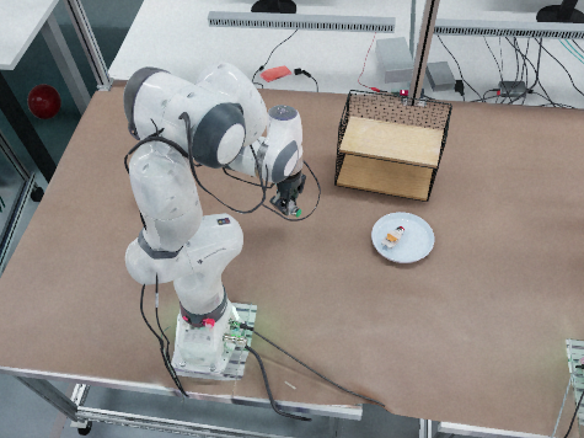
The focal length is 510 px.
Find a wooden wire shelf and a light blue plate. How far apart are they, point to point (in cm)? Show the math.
Wooden wire shelf: at (397, 172), depth ≈ 164.6 cm
Light blue plate: at (414, 236), depth ≈ 153.0 cm
Offset across the image ≈ 22.2 cm
Depth offset = 164.6 - 153.0 = 11.6 cm
Straight-line distance = √(offset across the image² + depth offset²) = √(22.2² + 11.6²) = 25.0 cm
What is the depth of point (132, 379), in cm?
133.4
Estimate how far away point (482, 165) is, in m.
1.676
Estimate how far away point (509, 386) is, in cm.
128.2
